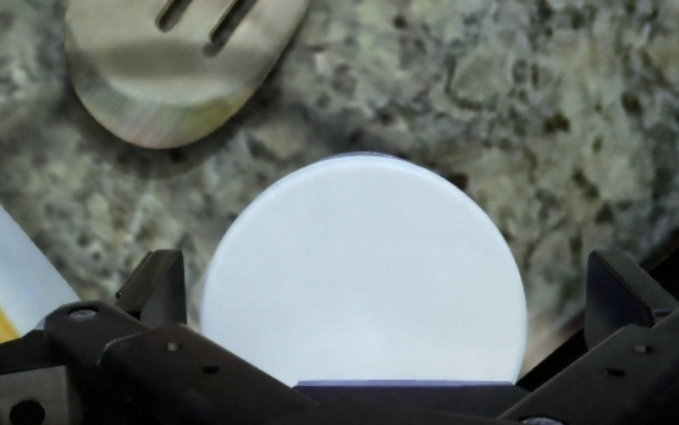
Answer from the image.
The estimated depth of the surface at column 443, row 225 from the camera is 0.154 metres.
Relative to the surface at column 581, row 386, the surface at column 208, row 81 is further back by 0.130 metres.
The depth of the slotted wooden spatula at column 109, row 28 is 0.221 metres.
Looking through the camera, the surface at column 11, row 286 is about 0.193 metres away.
